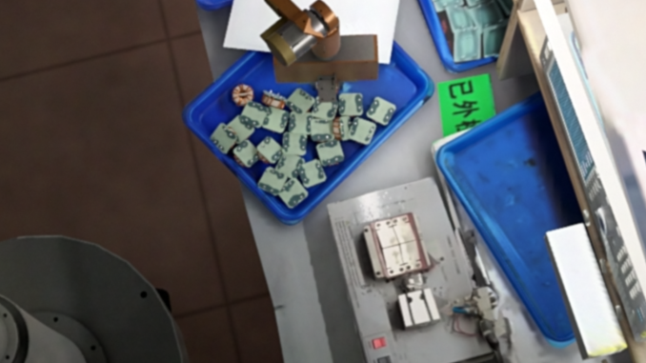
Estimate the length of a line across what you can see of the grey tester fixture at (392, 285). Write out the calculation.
Physical span ≈ 19.1 cm
Endpoints: (347, 298), (472, 264)
Span in the image = √((472 - 347)² + (298 - 264)²) = 130 px
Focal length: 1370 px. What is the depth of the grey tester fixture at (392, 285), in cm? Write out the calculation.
Distance from the camera = focal length · physical span / span in the image = 1370 · 19.1 / 130 = 201.3 cm
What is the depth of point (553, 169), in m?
2.06
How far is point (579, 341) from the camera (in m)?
1.70
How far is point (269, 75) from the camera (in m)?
2.18
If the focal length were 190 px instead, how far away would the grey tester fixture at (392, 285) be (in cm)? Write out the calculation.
Distance from the camera = focal length · physical span / span in the image = 190 · 19.1 / 130 = 27.9 cm
